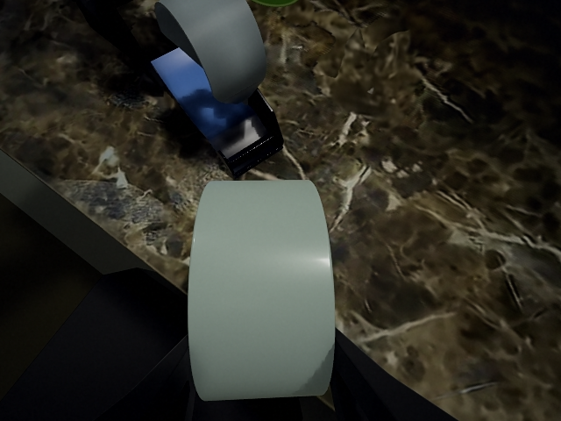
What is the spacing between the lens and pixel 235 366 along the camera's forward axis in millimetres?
89

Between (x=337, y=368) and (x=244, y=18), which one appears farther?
(x=244, y=18)

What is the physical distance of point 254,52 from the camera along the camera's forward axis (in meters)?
0.170

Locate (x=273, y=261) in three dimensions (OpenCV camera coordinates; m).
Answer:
(-0.003, 0.017, 0.090)

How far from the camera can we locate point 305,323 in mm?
88

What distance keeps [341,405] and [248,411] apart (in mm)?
673

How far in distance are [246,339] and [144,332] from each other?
70.3cm

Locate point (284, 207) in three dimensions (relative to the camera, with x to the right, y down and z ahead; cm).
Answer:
(0.1, -0.1, 10.2)

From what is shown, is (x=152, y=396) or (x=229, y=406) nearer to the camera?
(x=152, y=396)

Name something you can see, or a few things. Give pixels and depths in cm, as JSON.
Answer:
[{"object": "tape roll", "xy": [277, 266], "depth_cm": 9.0}, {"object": "tape dispenser", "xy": [205, 53], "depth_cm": 15.6}]

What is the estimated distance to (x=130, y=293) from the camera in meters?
0.680

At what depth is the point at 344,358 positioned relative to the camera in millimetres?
80

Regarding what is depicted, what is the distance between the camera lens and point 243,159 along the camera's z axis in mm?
242

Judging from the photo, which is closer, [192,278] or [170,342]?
[192,278]

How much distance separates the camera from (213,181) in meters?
0.122

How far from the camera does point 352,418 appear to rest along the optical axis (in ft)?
0.271

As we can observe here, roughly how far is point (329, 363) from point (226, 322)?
0.038m

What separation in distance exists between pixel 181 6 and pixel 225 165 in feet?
0.377
